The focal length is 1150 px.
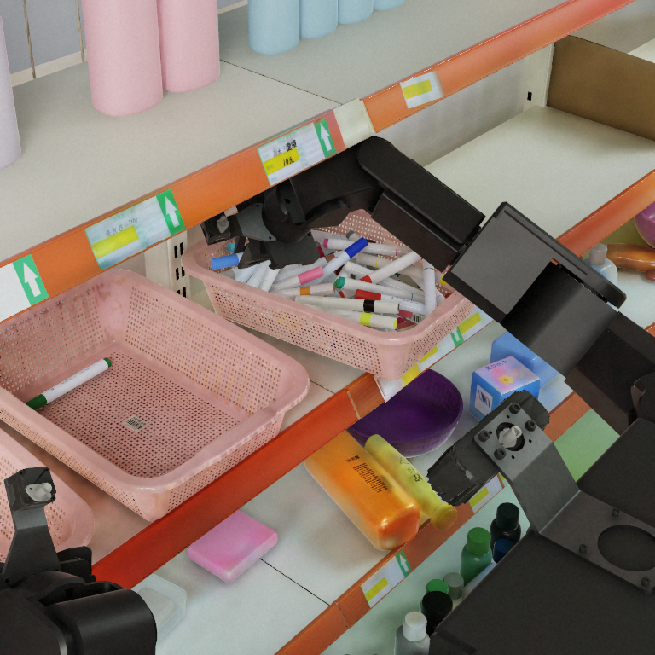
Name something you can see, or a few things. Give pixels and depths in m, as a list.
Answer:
- orange bottle (377,489): 1.661 m
- white marker (314,275): 1.447 m
- pink basket (194,265): 1.434 m

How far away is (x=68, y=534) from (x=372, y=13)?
0.717 meters

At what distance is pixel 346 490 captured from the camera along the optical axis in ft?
5.512

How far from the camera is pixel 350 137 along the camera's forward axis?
3.729 feet

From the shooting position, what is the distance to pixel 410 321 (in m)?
1.417

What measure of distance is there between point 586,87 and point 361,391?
90.2cm

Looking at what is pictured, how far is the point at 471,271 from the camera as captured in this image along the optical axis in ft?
3.913

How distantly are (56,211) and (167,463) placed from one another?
1.237 feet

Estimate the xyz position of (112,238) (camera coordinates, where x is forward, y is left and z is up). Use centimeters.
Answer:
(94.3, 17.6, 7.3)

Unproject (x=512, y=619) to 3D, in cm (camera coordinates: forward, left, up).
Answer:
(67.2, -10.8, -17.1)

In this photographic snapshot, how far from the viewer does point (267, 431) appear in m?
1.255

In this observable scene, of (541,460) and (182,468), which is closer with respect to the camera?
(541,460)

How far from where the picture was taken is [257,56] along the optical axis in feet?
4.161

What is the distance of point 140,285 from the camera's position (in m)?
1.395

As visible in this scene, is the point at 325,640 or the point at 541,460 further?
the point at 325,640

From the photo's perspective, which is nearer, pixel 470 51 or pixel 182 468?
pixel 182 468

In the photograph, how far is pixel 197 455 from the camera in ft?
3.757

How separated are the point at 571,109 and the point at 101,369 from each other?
3.482ft
